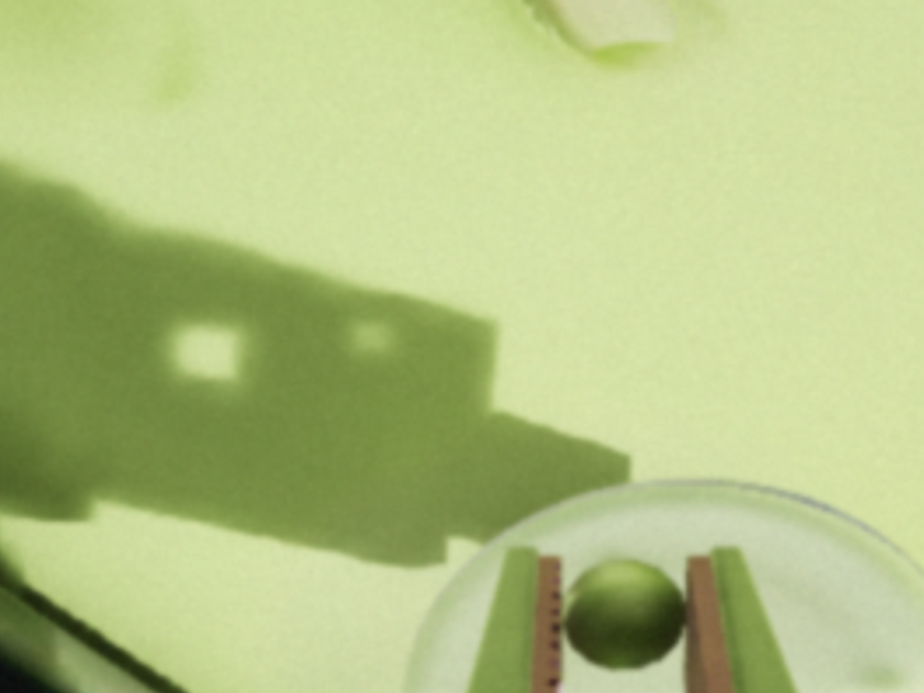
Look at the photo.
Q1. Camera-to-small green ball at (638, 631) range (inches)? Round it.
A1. approx. 8 in

